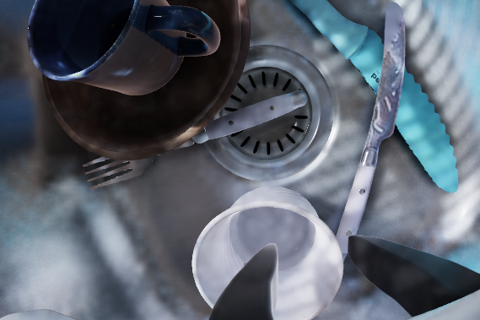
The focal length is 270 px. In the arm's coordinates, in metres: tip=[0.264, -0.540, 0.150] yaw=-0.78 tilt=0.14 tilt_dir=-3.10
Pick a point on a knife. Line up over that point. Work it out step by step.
Knife: at (396, 41)
Spot straight below the gripper: (304, 214)
Offset right in the picture: about 0.080 m
Offset up in the picture: about 0.135 m
Picture right, in the arm's axes = (cos(yaw), sin(yaw)) = (cos(-0.78), sin(-0.78)) = (0.711, -0.703)
Picture up, in the arm's axes = (-sin(yaw), cos(yaw)) = (0.703, 0.711)
Move = offset right * picture right + offset up * picture up = 0.080 * (0.711, -0.703) + 0.135 * (0.703, 0.711) = (0.152, 0.040) m
Goal = tip + move = (0.264, -0.540) + (0.152, 0.040) = (0.416, -0.500) m
Distance to move = sqrt(0.152^2 + 0.040^2) = 0.157 m
Already lined up (within 0.02 m)? 0.157 >= 0.02, so no
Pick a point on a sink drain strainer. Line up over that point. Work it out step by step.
Sink drain strainer: at (306, 73)
Spot straight below the gripper: (304, 214)
Offset right in the picture: about 0.006 m
Offset up in the picture: about 0.112 m
Picture right, in the arm's axes = (cos(yaw), sin(yaw)) = (cos(-0.78), sin(-0.78)) = (0.711, -0.703)
Picture up, in the arm's axes = (-sin(yaw), cos(yaw)) = (0.703, 0.711)
Move = offset right * picture right + offset up * picture up = 0.006 * (0.711, -0.703) + 0.112 * (0.703, 0.711) = (0.083, 0.075) m
Goal = tip + move = (0.264, -0.540) + (0.083, 0.075) = (0.347, -0.465) m
Distance to move = sqrt(0.083^2 + 0.075^2) = 0.112 m
Already lined up (within 0.02 m)? 0.112 >= 0.02, so no
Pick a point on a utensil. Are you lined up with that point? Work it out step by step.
Utensil: at (241, 118)
Spot straight below the gripper: (304, 214)
Offset right in the picture: about -0.048 m
Offset up in the picture: about 0.078 m
Picture right, in the arm's axes = (cos(yaw), sin(yaw)) = (cos(-0.78), sin(-0.78)) = (0.711, -0.703)
Picture up, in the arm's axes = (-sin(yaw), cos(yaw)) = (0.703, 0.711)
Move = offset right * picture right + offset up * picture up = -0.048 * (0.711, -0.703) + 0.078 * (0.703, 0.711) = (0.021, 0.089) m
Goal = tip + move = (0.264, -0.540) + (0.021, 0.089) = (0.285, -0.451) m
Distance to move = sqrt(0.021^2 + 0.089^2) = 0.091 m
Lined up (within 0.02 m)? 0.091 >= 0.02, so no
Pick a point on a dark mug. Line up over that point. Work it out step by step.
Dark mug: at (100, 18)
Spot straight below the gripper: (304, 214)
Offset right in the picture: about -0.162 m
Offset up in the picture: about 0.167 m
Picture right, in the arm's axes = (cos(yaw), sin(yaw)) = (cos(-0.78), sin(-0.78)) = (0.711, -0.703)
Picture up, in the arm's axes = (-sin(yaw), cos(yaw)) = (0.703, 0.711)
Move = offset right * picture right + offset up * picture up = -0.162 * (0.711, -0.703) + 0.167 * (0.703, 0.711) = (0.002, 0.233) m
Goal = tip + move = (0.264, -0.540) + (0.002, 0.233) = (0.266, -0.307) m
Distance to move = sqrt(0.002^2 + 0.233^2) = 0.233 m
Already lined up (within 0.02 m)? 0.233 >= 0.02, so no
